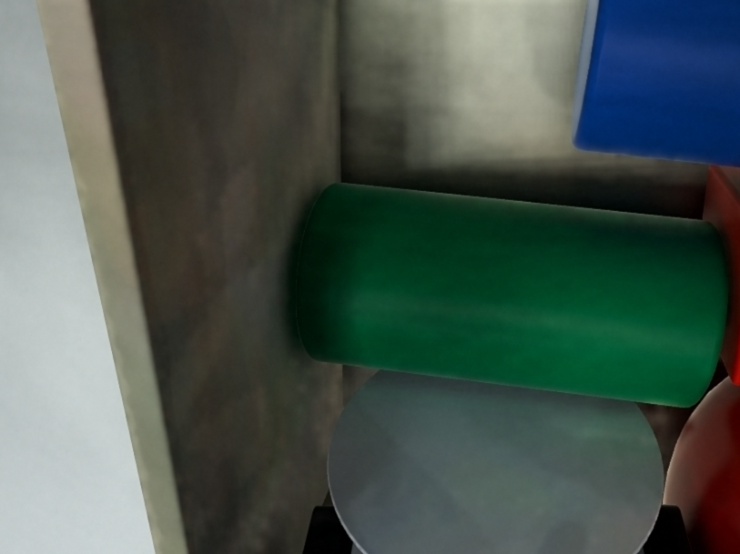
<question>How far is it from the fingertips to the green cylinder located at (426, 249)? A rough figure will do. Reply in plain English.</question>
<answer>The separation between the fingertips and the green cylinder located at (426, 249) measures 2 inches.</answer>
